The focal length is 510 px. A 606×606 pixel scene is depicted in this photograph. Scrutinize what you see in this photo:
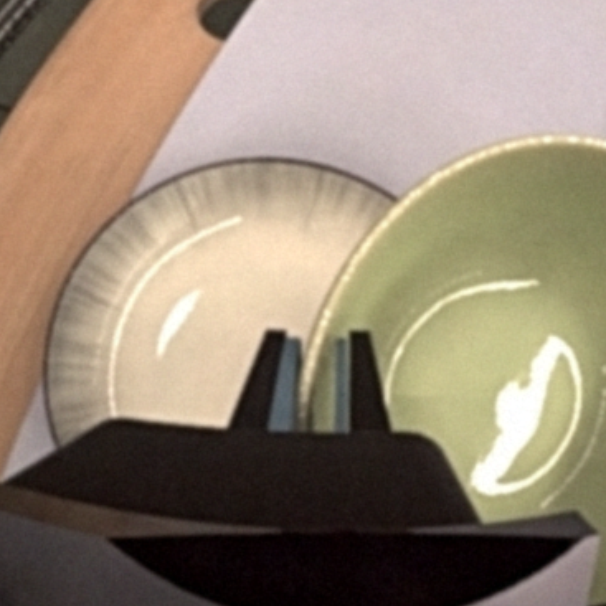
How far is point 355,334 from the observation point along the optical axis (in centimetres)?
10.1

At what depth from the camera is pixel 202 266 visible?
0.724 feet

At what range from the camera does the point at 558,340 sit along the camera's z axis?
0.149 meters

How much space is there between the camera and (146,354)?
21.5 centimetres

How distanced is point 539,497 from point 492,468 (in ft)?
0.065

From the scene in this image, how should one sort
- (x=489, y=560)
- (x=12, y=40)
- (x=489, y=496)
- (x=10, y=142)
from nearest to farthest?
(x=489, y=560), (x=489, y=496), (x=10, y=142), (x=12, y=40)

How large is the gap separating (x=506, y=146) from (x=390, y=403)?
0.081 m

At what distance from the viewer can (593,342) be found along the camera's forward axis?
0.485 ft

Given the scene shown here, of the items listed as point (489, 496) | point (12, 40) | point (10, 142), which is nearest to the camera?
point (489, 496)

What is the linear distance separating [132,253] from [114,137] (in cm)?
8.2

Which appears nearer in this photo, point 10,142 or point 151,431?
point 151,431

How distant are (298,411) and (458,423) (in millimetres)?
74

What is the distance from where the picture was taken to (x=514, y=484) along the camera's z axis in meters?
0.145

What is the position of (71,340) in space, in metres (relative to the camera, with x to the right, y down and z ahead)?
(-0.095, 0.019, 0.199)

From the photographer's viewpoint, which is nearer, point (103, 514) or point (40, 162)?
point (103, 514)

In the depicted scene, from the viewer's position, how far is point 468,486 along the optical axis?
0.144 m

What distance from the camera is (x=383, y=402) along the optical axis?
8.2cm

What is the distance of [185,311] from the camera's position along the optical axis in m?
0.218

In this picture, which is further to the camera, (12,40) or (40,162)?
(12,40)

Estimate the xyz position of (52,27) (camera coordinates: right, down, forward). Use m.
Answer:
(-0.557, -0.556, 0.897)

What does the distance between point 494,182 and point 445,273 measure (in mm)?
41

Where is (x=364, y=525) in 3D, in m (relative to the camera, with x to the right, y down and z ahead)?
(0.002, 0.009, 0.019)

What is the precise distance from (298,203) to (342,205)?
0.064 feet
